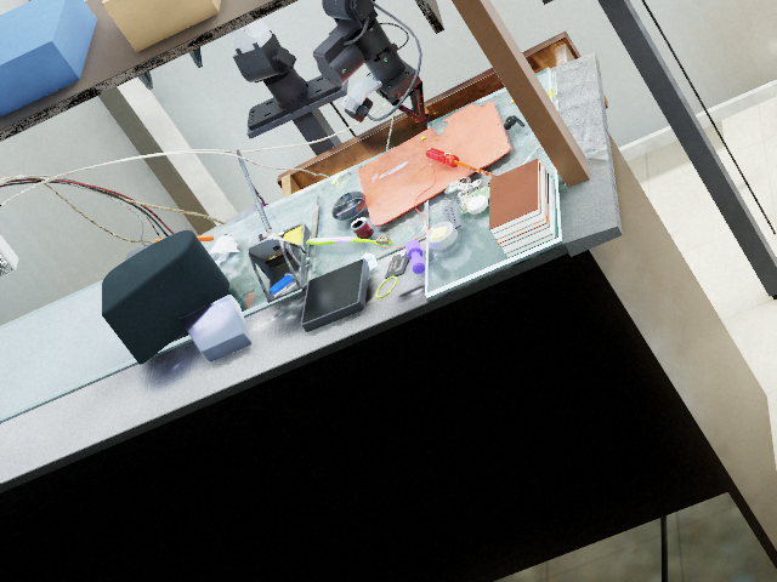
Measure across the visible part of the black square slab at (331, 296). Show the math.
True size: about 11.6 cm
Opposite edges: (303, 308), (367, 282)
Apparent size = sqrt((367 - 303)^2 + (308 - 282)^2) = 69 px
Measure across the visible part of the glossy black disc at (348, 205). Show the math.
True size: about 6.5 cm
Opposite edges: (332, 214), (366, 197)
Apparent size = sqrt((366 - 332)^2 + (214 - 197)^2) = 38 px
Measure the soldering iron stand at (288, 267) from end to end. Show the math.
True size: about 11.1 cm
Opposite edges: (275, 232), (298, 290)
Apparent size = sqrt((298 - 275)^2 + (290 - 232)^2) = 62 px
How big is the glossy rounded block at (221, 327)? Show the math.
True size: about 9.3 cm
Opposite edges: (194, 342), (243, 317)
Apparent size = sqrt((243 - 194)^2 + (342 - 317)^2) = 55 px
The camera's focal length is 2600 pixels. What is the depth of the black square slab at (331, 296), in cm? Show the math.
Distance = focal length * true size / apparent size = 2600 * 11.6 / 69 = 437.1 cm
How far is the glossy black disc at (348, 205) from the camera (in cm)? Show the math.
Distance = focal length * true size / apparent size = 2600 * 6.5 / 38 = 444.7 cm
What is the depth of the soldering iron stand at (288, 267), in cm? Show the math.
Distance = focal length * true size / apparent size = 2600 * 11.1 / 62 = 465.5 cm
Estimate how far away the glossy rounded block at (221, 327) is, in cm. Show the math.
Distance = focal length * true size / apparent size = 2600 * 9.3 / 55 = 439.6 cm
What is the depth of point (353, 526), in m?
4.455
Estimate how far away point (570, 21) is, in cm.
551.6
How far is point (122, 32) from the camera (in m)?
3.925
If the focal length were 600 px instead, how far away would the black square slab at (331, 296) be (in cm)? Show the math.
Distance = focal length * true size / apparent size = 600 * 11.6 / 69 = 100.9 cm
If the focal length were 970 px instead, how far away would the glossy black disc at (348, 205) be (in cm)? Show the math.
Distance = focal length * true size / apparent size = 970 * 6.5 / 38 = 165.9 cm
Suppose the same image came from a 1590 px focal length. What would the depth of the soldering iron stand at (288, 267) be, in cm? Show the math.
Distance = focal length * true size / apparent size = 1590 * 11.1 / 62 = 284.7 cm
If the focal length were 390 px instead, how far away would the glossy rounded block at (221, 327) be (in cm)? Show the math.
Distance = focal length * true size / apparent size = 390 * 9.3 / 55 = 65.9 cm
